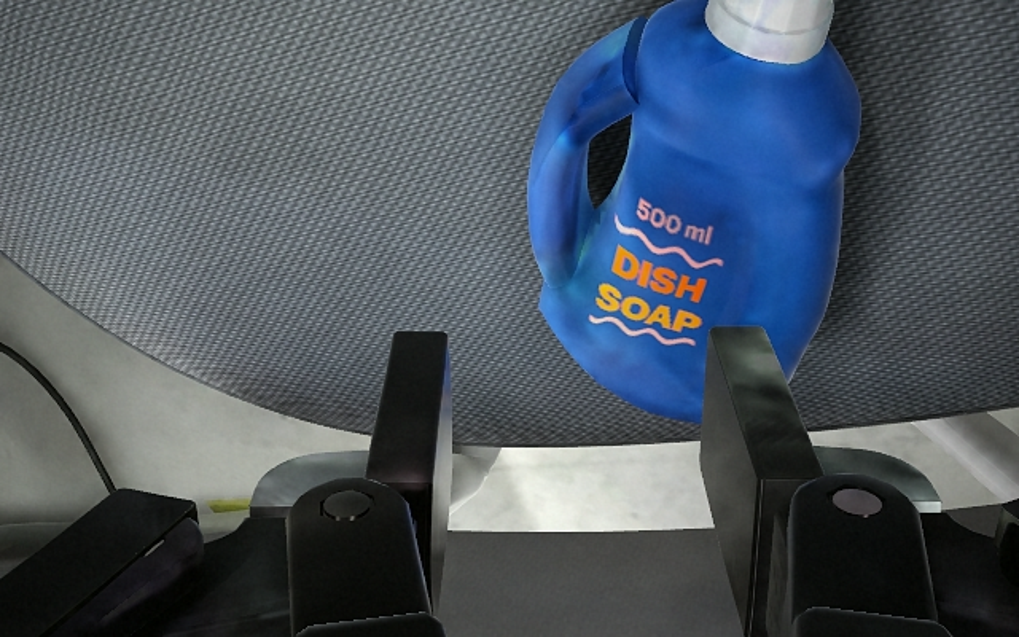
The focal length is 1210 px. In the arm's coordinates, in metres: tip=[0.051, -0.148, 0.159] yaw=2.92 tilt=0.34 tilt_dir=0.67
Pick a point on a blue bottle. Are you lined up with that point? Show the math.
Blue bottle: at (744, 206)
Spot straight below the gripper: (673, 27)
Offset right in the image ~ 0.019 m
Offset up in the image ~ -0.032 m
Image right, in the arm's axes = (cos(yaw), sin(yaw)) = (cos(2.92), sin(2.92)) = (-0.976, 0.220)
Image up, in the arm's axes = (-sin(yaw), cos(yaw)) = (-0.220, -0.976)
Move = offset right * image right + offset up * image up = 0.019 * (-0.976, 0.220) + (-0.032) * (-0.220, -0.976) = (-0.012, 0.035) m
Goal = tip + move = (0.051, -0.148) + (-0.012, 0.035) = (0.039, -0.113) m
Length of the move = sqrt((-0.012)**2 + 0.035**2) = 0.037 m
Lined up (within 0.02 m)? 0.037 >= 0.02, so no
